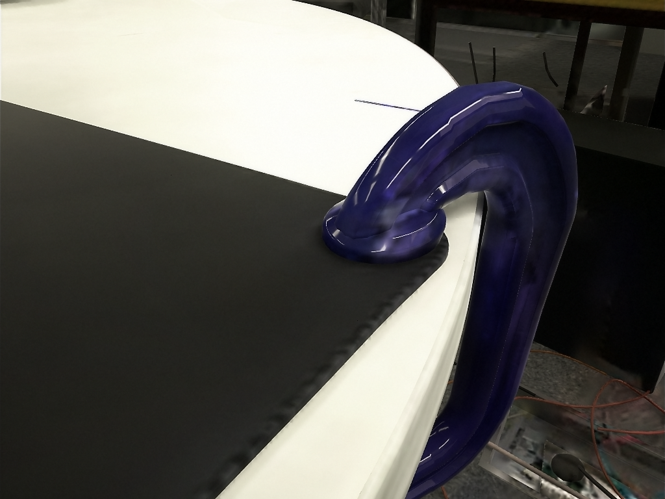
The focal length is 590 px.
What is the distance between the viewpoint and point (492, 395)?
264 millimetres

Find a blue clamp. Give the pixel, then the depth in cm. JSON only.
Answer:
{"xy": [511, 291], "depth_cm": 21.8}

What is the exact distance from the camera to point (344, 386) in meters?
0.120

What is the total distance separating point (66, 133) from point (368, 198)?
0.519 feet

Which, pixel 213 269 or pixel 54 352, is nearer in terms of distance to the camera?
pixel 54 352

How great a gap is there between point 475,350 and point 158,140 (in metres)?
0.157

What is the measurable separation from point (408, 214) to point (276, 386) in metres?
0.067

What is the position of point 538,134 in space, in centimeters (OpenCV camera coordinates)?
(6.2, -3.5, 18.0)

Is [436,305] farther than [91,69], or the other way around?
[91,69]

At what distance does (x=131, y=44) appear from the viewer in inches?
16.76

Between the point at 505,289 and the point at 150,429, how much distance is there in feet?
0.482

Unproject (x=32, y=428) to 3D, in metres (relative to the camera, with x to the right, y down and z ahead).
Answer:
(-0.055, 0.033, 0.108)

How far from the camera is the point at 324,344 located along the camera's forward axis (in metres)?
0.129

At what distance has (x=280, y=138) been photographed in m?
0.251

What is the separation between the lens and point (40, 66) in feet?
1.200

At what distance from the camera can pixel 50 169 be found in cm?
21.5

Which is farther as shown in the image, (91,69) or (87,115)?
(91,69)

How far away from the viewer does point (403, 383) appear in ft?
0.398
